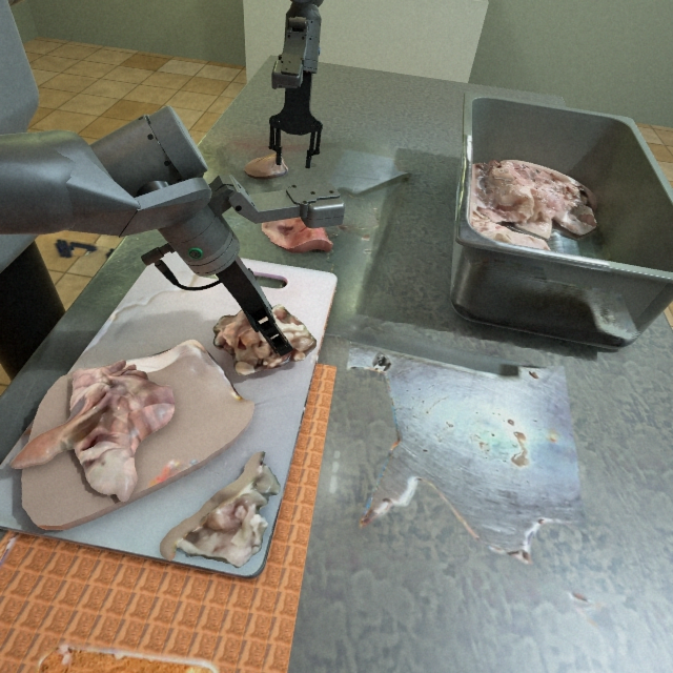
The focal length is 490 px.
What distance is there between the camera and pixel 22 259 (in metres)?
0.727

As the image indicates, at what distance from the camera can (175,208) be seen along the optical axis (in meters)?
0.381

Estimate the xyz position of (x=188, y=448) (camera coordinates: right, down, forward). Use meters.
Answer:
(-0.155, 0.118, 0.513)

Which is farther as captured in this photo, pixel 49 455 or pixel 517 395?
pixel 517 395

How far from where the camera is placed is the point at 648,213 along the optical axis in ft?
2.517

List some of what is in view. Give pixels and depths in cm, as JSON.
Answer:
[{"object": "large deep tray", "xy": [632, 199], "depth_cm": 82.9}, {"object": "pale meat slab", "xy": [220, 415], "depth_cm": 54.4}]

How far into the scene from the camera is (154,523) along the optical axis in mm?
475

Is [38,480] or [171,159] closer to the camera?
[171,159]

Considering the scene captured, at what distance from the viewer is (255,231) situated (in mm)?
843

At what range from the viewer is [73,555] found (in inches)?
17.98

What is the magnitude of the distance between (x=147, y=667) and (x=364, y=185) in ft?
2.780

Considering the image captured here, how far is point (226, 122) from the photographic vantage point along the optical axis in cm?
113.4

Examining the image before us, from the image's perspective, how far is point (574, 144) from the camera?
3.207 ft

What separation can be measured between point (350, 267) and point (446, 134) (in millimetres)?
603

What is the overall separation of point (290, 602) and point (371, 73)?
4.738ft

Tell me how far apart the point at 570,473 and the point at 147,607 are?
465 mm

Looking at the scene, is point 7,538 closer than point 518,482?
Yes

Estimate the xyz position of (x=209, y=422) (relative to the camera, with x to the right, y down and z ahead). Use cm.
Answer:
(-13.9, 9.4, 53.7)
